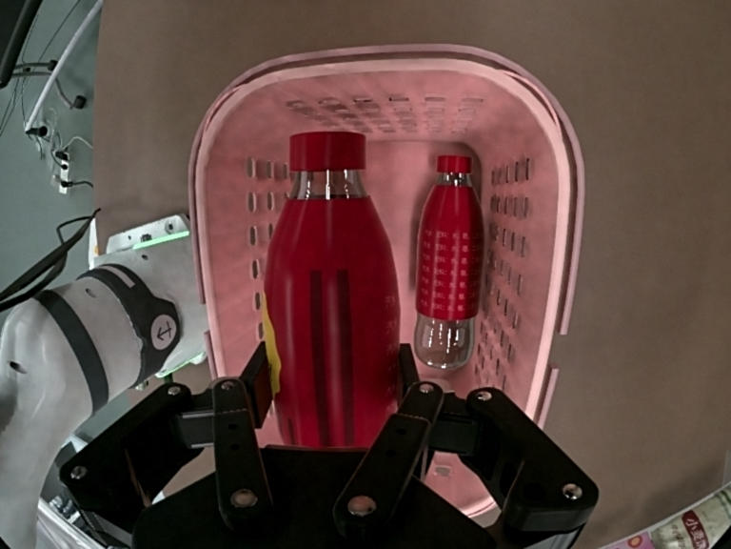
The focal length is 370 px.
Operator: Estimate the camera's range to the clear acrylic shelf @ [653, 528]. (in millimeters) Digits only.
Robot: 303
Operator: camera distance: pixel [299, 91] less than pixel [630, 277]? (yes/no)
Robot: Yes
Operator: depth of pixel [647, 542] relative to pixel [281, 362], how much more
(in millimeters) Digits only.
Robot: 156
Operator: I need to know which is nearer the camera, pixel [621, 342] or pixel [580, 43].
Robot: pixel [580, 43]
Operator: From the camera, how far is pixel [408, 291], in millimeters? Digits only.
Robot: 352
